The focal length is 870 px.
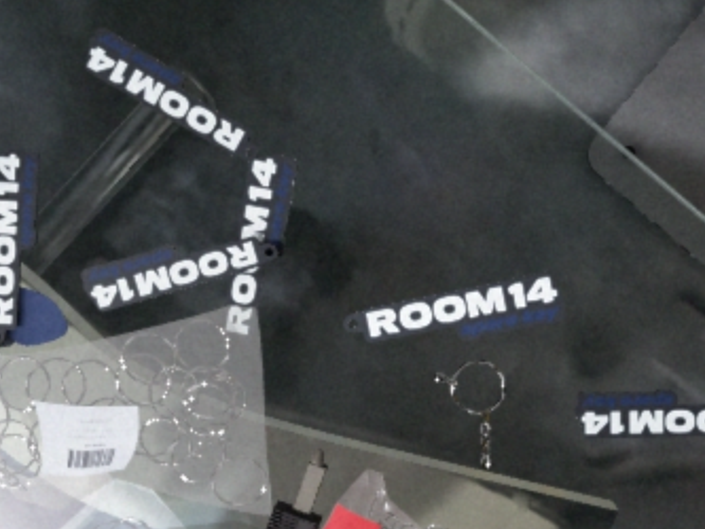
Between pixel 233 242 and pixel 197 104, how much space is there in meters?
0.063

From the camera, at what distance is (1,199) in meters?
0.409

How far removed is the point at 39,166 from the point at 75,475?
5.43 inches

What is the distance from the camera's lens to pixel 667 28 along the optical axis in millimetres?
1111

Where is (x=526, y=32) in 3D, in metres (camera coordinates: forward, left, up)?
(1.131, -0.229, 0.303)

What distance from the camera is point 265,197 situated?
39.7 centimetres

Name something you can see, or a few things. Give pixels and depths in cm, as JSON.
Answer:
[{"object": "black keychain tag", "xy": [413, 316], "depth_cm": 39.1}, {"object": "dark tag", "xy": [142, 79], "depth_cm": 40.1}, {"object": "black name tag", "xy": [121, 286], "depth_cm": 40.5}]

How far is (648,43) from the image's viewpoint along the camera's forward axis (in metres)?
1.114

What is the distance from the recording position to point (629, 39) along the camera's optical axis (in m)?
1.117

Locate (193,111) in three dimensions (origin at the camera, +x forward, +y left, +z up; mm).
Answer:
(399, 70, 68)

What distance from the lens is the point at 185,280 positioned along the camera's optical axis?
40.1 cm

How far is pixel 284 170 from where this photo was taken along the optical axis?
1.298 feet

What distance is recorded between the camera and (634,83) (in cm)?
111.8
